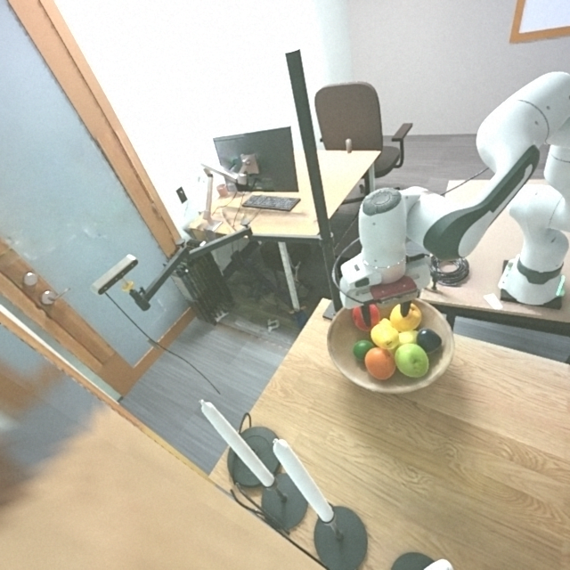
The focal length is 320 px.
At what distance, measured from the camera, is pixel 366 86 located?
198.9 cm

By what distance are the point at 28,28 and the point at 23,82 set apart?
0.689ft

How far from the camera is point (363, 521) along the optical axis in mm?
684

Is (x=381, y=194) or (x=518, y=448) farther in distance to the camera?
(x=518, y=448)

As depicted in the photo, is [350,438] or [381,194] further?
[350,438]

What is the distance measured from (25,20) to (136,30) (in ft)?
1.76

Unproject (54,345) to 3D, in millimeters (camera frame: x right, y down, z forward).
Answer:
(-1209, 316, 1703)

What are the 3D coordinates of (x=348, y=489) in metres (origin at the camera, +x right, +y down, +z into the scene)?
(0.144, 0.461, 0.731)

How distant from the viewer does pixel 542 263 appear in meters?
1.00

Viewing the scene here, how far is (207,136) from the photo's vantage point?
2.23 metres

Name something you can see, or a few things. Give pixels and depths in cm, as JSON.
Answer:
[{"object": "orange fruit", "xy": [378, 360], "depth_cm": 82.6}, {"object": "white candle", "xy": [316, 500], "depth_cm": 44.1}, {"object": "green apple", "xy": [411, 360], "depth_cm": 79.5}, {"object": "tall dark candle holder", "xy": [346, 530], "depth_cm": 67.4}]

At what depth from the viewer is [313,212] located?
1.91 metres

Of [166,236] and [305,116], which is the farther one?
[166,236]

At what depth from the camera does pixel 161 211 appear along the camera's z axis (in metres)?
2.02

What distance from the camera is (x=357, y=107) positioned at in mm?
2119

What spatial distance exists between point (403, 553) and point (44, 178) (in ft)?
6.21

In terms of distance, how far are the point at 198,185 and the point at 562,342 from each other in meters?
2.35

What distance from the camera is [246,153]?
1.80 m
